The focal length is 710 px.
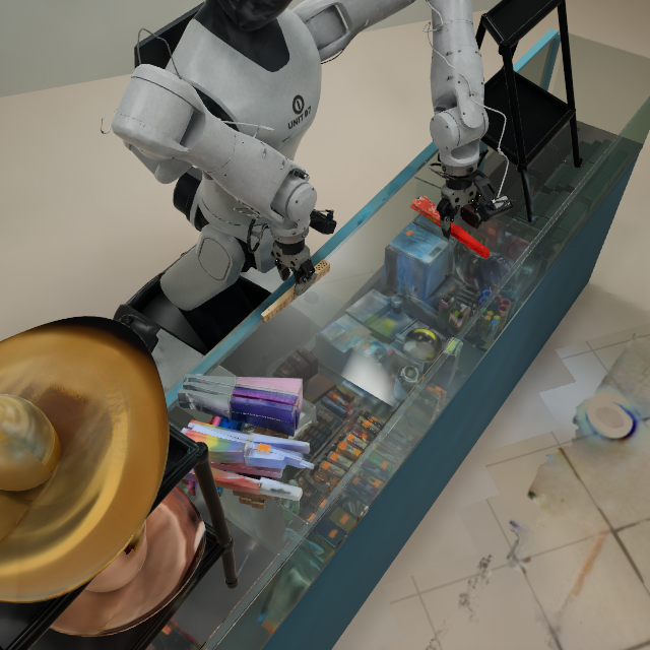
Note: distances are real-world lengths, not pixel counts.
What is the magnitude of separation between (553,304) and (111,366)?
175.1cm

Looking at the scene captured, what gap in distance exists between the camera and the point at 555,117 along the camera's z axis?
169.3 cm

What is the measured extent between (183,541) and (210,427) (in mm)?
258

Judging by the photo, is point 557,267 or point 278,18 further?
point 557,267

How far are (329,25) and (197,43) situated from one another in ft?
1.131

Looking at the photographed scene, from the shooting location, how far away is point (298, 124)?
1434 mm

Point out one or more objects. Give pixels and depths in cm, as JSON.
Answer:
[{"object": "black rack", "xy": [520, 99], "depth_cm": 174.4}, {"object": "beige wooden fan", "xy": [280, 306], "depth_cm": 147.2}, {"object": "folded red fan", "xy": [464, 236], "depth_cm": 159.3}]

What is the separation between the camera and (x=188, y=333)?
92.40 inches

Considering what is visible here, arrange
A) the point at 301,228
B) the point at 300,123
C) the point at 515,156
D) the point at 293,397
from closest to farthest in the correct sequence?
the point at 293,397, the point at 301,228, the point at 300,123, the point at 515,156

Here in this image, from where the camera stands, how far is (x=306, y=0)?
1.540 m

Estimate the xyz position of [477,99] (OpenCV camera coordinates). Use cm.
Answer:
(30.1, -44.4, 139.2)

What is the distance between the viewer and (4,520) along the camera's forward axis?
0.755 meters

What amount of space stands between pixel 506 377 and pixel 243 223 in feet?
3.316

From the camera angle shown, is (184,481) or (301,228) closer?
(184,481)

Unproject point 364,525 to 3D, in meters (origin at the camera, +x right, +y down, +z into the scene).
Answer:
(0.085, 0.438, 1.546)

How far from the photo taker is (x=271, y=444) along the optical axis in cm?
117.7

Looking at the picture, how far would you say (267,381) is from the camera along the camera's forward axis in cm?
122.9

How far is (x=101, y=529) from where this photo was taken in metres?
0.729
